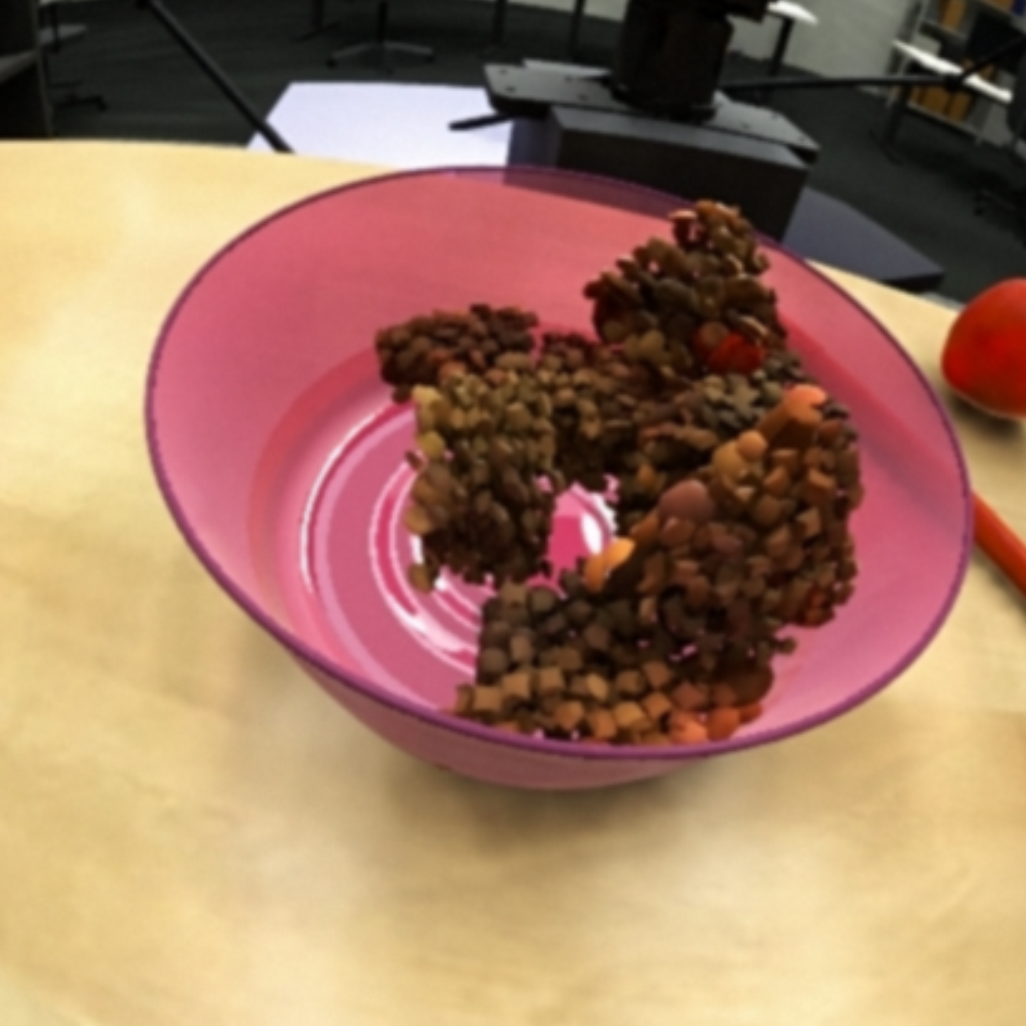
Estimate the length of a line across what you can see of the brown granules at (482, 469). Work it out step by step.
True span ~ 3.2 cm
Endpoints: (479, 377), (486, 575)
Span in the image = sqrt((486 - 479)**2 + (575 - 377)**2) = 198 px
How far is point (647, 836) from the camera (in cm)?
9.5
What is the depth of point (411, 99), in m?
0.801
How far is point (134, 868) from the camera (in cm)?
7.5
